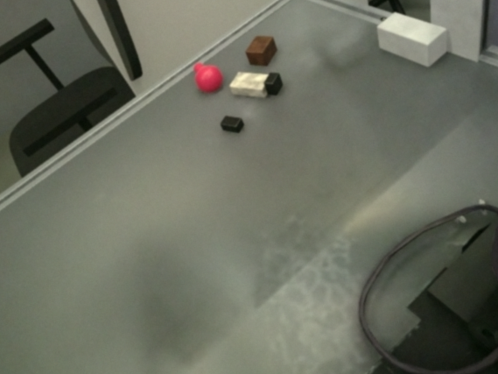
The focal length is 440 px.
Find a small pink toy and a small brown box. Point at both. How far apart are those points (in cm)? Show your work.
Small pink toy: at (210, 77), depth ≈ 82.4 cm
Small brown box: at (256, 50), depth ≈ 83.3 cm
Gap in the image plane ≈ 10.0 cm
Depth gap = 83.3 − 82.4 = 0.9 cm
Distance = √(gap in the image plane² + depth gap²) = √(10.0² + 0.9²) = 10.0 cm
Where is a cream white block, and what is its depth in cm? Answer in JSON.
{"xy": [248, 80], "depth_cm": 80.0}
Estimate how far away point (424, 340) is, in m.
0.45
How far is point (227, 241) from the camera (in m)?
0.61
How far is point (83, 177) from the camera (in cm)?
80.1
